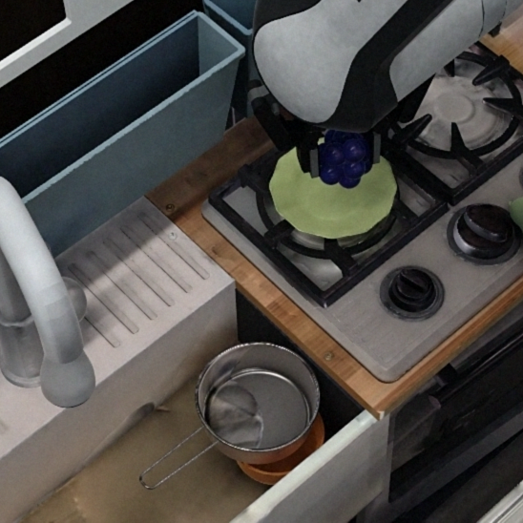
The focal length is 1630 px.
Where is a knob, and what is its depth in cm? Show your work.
Pixel: (470, 235)
Endpoints: (453, 231), (514, 231)
Size in the image = 514 - 453 = 61 px
Actual size ≈ 4.7 cm
Distance = focal length · actual size / size in the image = 1630 · 4.7 / 61 = 125.6 cm
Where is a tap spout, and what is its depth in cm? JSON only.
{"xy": [39, 282], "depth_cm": 98.8}
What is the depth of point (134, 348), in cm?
123.8
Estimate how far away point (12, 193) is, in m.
1.02
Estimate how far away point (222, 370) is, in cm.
126.6
